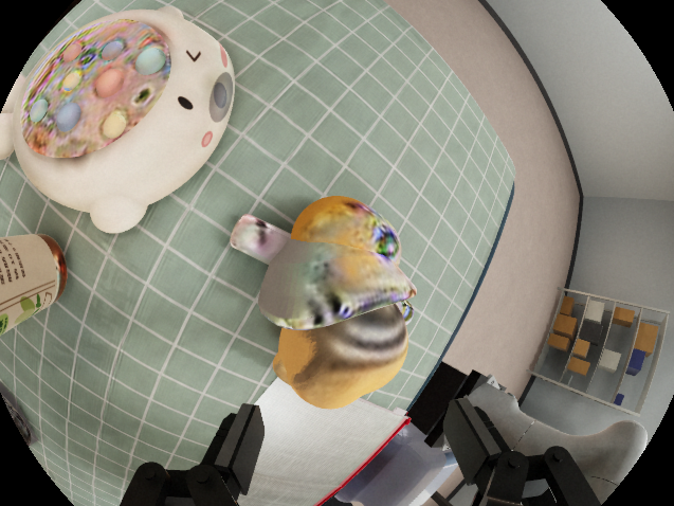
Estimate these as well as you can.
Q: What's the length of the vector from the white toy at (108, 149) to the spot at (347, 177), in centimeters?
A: About 21.1 centimeters.
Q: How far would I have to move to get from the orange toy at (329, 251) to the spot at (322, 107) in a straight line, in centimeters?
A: About 16.0 centimeters.
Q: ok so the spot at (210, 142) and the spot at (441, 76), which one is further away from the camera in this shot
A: The spot at (441, 76).
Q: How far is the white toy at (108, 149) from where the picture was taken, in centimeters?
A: About 10.9 centimeters.
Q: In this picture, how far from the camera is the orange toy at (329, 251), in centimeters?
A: About 15.3 centimeters.
